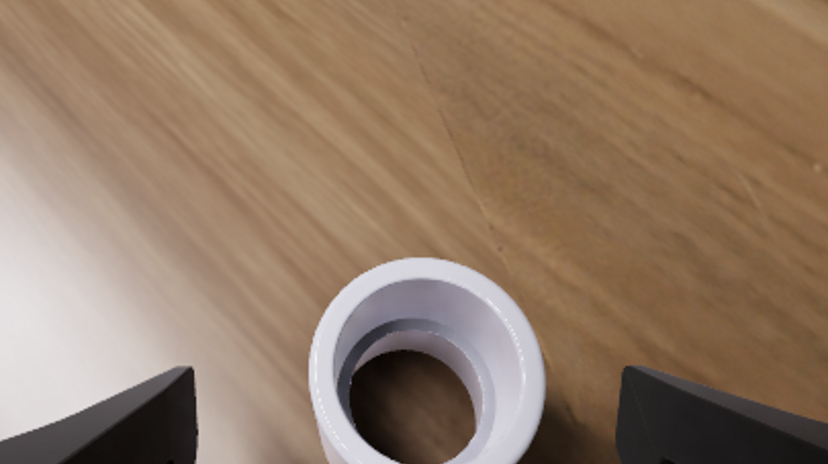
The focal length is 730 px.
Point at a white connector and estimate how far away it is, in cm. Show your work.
Pixel: (430, 289)
Edge pixels: (319, 433), (531, 327)
Size in the image = √((531 − 319)² + (433 − 327)²) = 237 px
Actual size ≈ 3.3 cm
Distance = focal length × actual size ÷ size in the image = 730 × 3.3 ÷ 237 = 10.2 cm
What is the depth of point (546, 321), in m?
0.147
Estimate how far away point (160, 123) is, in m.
0.172
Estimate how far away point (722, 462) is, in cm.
8.2
